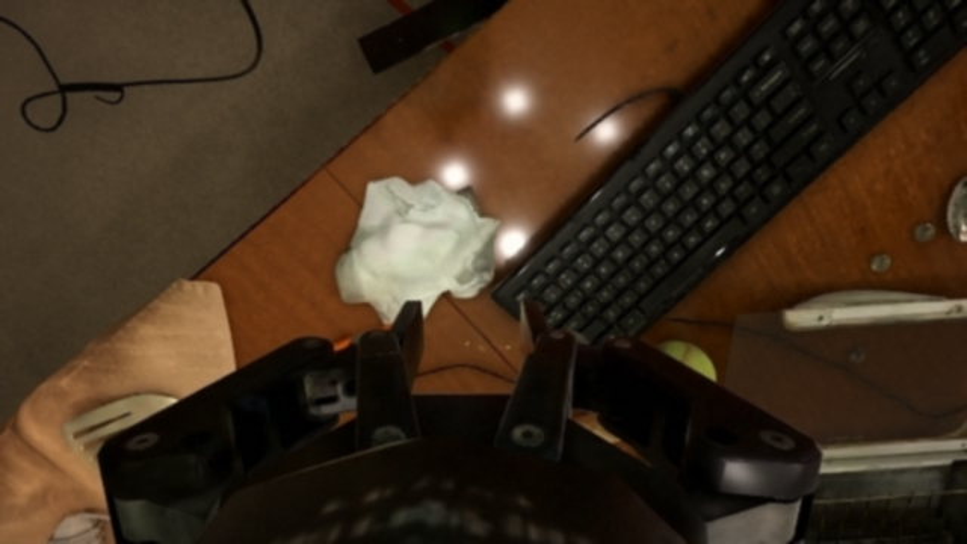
For alignment with the orange-handled spatula at pixel [138, 410], how should the TCP move across and up or down in its own frame, in cm?
32.0 cm to the left, 16.1 cm down
How far must the jaws travel forward to reach the level of the spot at [597, 269], in cm?
19.8 cm
Gripper aimed at the white crumpled cloth, within 2 cm?
No
Compute the up-down displacement of the spot at [642, 120] from the gripper's pointing axis in the gripper frame. Measure in cm.
9.9 cm up
how far left or right do the fingers have to go to be in line with the spot at [597, 269]
Measure in cm.
10.5 cm to the right
Does the spot at [330, 330] lie on the left-hand or right-hand side of the gripper?
Left
